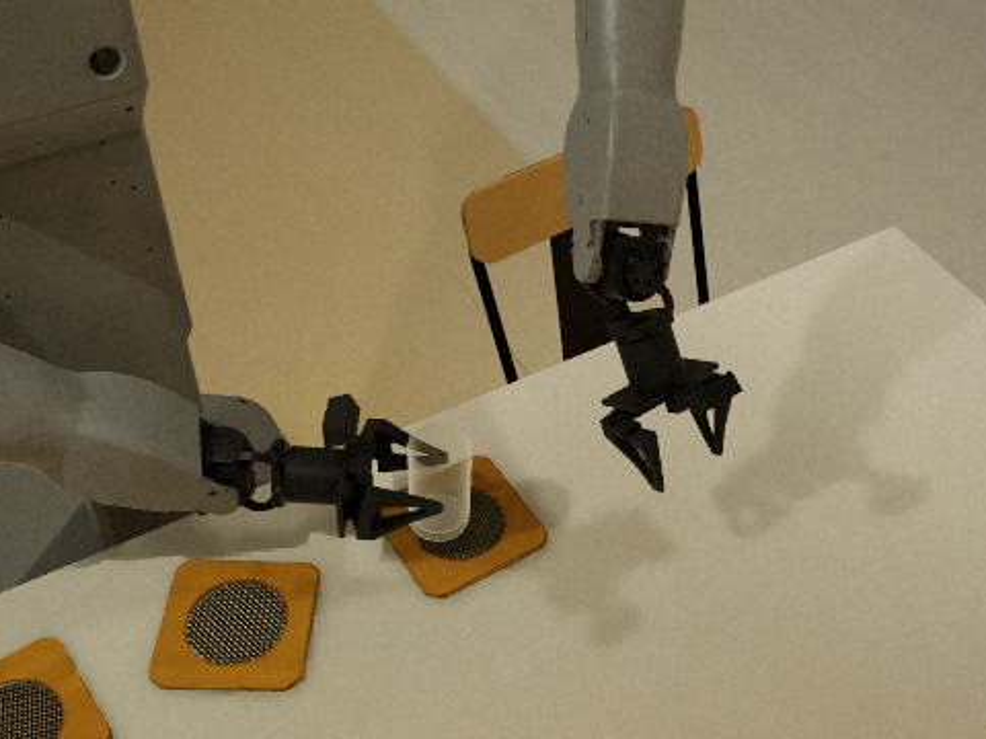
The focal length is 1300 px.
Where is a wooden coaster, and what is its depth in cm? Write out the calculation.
Location: (206, 639)
Opposite edges: (160, 623), (311, 627)
Span in pixels = √((311 − 160)² + (627 − 623)²) = 151 px
Real span ≈ 14.7 cm
Distance = focal length × real span ÷ span in pixels = 1300 × 14.7 ÷ 151 = 126.6 cm
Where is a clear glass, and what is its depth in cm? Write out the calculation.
Location: (432, 458)
Opposite edges: (439, 421), (439, 541)
Span in pixels = 541 − 421 = 120 px
Real span ≈ 12.8 cm
Distance = focal length × real span ÷ span in pixels = 1300 × 12.8 ÷ 120 = 138.7 cm
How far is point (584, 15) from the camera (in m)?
1.197
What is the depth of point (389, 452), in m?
1.323
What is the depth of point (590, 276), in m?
1.203
